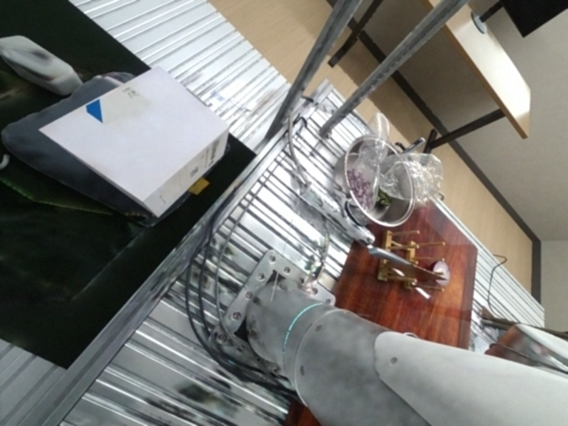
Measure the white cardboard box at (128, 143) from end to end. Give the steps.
True span ~ 22.4 cm
Edges: (102, 177), (178, 82)
Span in the image = sqrt((178 - 102)**2 + (177 - 82)**2) = 122 px
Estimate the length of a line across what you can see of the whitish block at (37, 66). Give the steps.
True span ~ 8.0 cm
Edges: (28, 81), (47, 51)
Span in the image = sqrt((47 - 28)**2 + (81 - 51)**2) = 36 px
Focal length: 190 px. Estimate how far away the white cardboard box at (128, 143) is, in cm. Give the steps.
Depth = focal length * true span / span in the image = 190 * 22.4 / 122 = 34.9 cm
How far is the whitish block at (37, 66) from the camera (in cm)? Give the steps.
Depth = focal length * true span / span in the image = 190 * 8.0 / 36 = 42.2 cm
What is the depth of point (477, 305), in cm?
74.9
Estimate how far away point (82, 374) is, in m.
0.312
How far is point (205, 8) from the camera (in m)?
0.639
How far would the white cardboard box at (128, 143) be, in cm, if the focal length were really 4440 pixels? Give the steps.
Depth = focal length * true span / span in the image = 4440 * 22.4 / 122 = 815.2 cm
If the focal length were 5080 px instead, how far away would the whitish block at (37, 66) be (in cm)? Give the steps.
Depth = focal length * true span / span in the image = 5080 * 8.0 / 36 = 1128.9 cm
